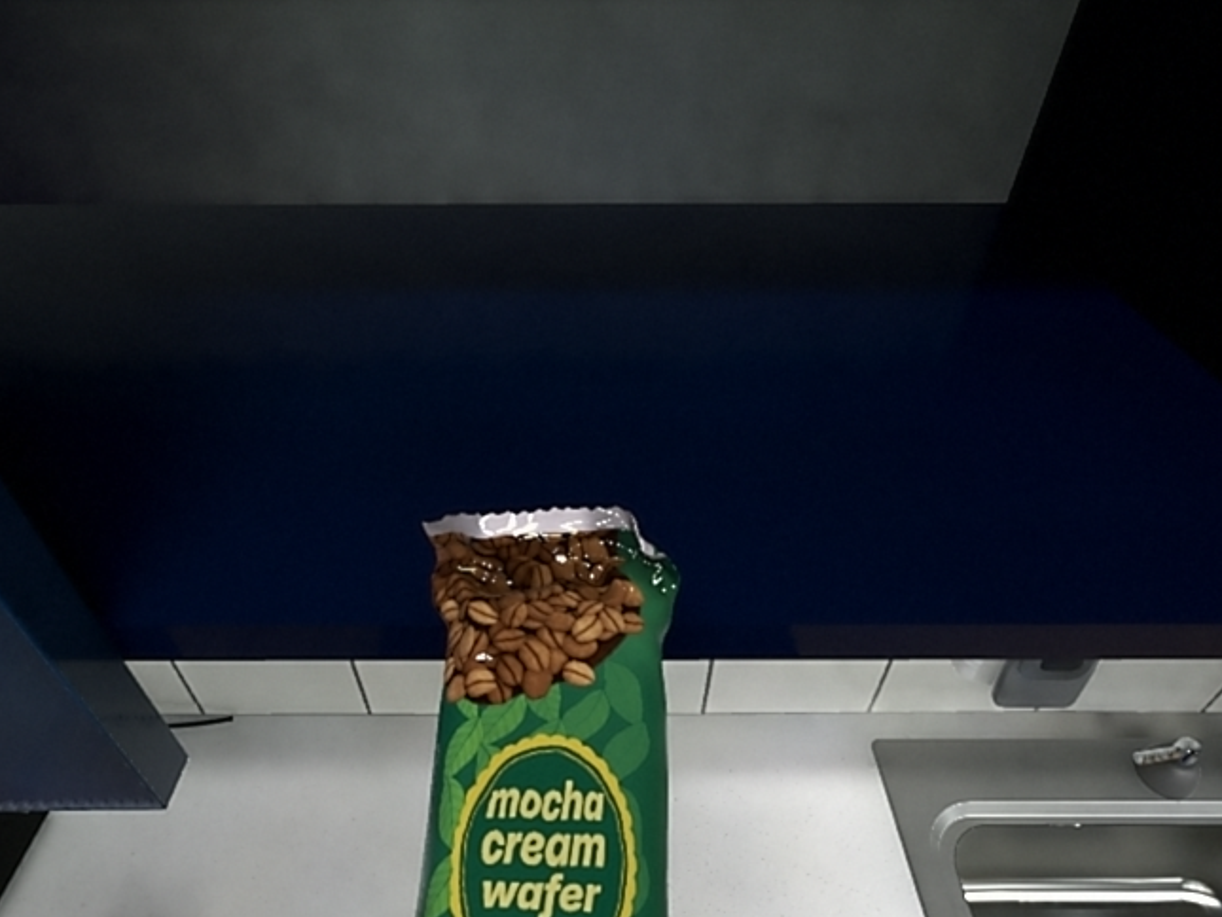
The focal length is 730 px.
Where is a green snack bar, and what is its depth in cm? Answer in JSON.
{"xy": [554, 730], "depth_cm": 12.3}
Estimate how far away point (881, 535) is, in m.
0.246
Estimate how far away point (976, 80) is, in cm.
43.1
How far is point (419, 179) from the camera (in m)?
0.466
